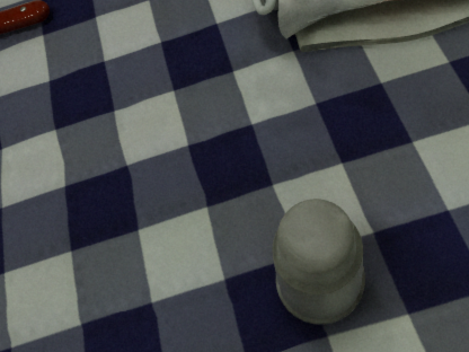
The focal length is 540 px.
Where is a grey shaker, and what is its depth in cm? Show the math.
Location: (327, 247)
Endpoints: (275, 267), (362, 256)
Size in the image = √((362 − 275)² + (267 − 256)²) = 88 px
Actual size ≈ 3.7 cm
Depth = focal length × actual size ÷ size in the image = 540 × 3.7 ÷ 88 = 22.7 cm
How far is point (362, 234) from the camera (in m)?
0.284
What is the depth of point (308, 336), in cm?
26.5
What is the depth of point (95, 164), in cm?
33.4
